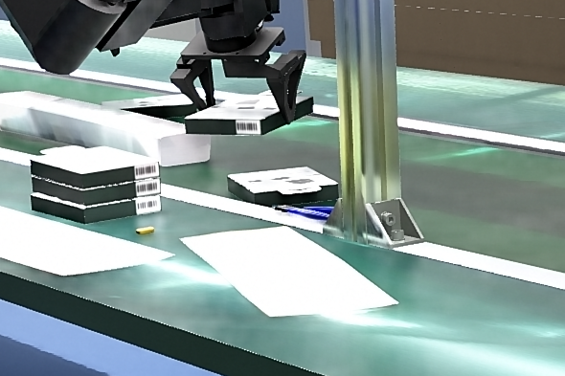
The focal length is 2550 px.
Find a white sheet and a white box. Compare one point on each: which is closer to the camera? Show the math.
White sheet: at (269, 256), depth ~ 247.1 cm
White box: at (229, 117), depth ~ 278.3 cm
Comparison: 247.1 < 278.3
Closer: white sheet
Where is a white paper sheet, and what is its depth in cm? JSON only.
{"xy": [7, 232], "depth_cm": 271.5}
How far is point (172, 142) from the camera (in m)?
3.108
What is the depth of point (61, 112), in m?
3.335
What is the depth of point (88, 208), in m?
2.732
